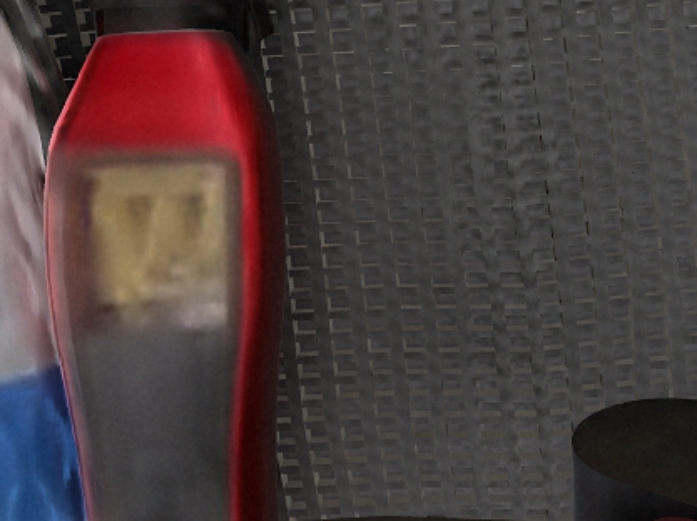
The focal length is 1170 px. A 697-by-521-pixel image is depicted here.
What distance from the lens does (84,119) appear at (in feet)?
0.61

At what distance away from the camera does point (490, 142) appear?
0.719ft

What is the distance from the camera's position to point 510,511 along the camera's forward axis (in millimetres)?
227

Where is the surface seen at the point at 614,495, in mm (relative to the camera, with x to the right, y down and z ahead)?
(31, 27, 134)

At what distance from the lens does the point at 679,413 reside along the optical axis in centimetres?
14.8

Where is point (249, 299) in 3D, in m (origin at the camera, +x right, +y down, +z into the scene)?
(-0.016, 0.006, 0.192)

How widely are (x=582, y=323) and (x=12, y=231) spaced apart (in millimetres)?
103

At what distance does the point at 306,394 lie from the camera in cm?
22.8

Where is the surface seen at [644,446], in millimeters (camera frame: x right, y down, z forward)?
(36, 23, 140)

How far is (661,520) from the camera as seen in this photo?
12.9 cm

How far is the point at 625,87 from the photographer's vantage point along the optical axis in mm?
215

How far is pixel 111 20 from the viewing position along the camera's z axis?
20.0 cm

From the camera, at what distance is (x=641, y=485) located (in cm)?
13.1
